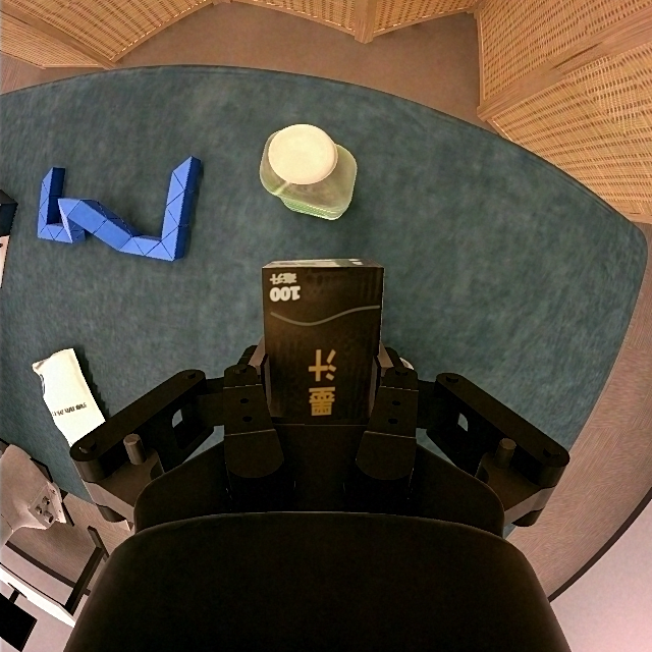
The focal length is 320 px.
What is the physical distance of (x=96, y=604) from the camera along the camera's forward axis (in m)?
0.019

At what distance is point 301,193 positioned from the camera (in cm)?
16.5

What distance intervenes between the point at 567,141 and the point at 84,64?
1703 mm

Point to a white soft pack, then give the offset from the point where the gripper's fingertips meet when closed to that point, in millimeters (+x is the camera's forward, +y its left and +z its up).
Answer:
[78, 417], offset (181, 334, -108)

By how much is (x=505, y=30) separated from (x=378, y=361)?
113.0 cm

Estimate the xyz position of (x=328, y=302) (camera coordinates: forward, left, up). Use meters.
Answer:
(0.126, -0.001, 0.009)

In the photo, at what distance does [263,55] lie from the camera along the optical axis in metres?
0.801

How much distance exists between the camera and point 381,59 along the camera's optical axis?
0.808m

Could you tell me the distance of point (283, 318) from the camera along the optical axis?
0.128 metres

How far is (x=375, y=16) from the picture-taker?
0.640 m

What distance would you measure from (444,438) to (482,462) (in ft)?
0.098

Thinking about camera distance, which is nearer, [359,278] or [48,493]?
[359,278]

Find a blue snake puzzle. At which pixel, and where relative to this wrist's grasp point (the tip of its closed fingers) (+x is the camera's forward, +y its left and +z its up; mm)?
(49, 201), offset (97, 314, 159)

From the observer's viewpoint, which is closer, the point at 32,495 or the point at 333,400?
the point at 333,400

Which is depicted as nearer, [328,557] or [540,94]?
[328,557]

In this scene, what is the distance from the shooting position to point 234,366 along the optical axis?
0.114m

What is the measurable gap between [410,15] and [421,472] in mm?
1233

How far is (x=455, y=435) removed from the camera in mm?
108

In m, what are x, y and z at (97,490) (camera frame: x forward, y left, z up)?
(0.062, 0.060, -0.044)
